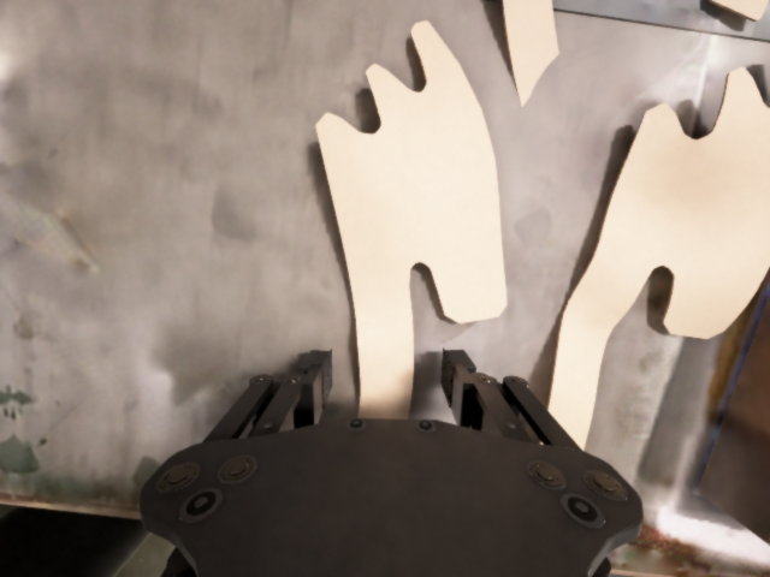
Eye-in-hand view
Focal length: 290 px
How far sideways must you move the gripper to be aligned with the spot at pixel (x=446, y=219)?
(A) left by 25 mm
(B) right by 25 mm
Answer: B
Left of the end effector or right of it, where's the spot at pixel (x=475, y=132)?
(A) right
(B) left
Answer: A
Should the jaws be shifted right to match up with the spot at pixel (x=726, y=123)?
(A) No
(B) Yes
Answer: B
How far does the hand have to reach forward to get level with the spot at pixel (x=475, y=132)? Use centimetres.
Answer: 1.3 cm
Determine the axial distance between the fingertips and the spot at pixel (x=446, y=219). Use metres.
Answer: 0.007 m
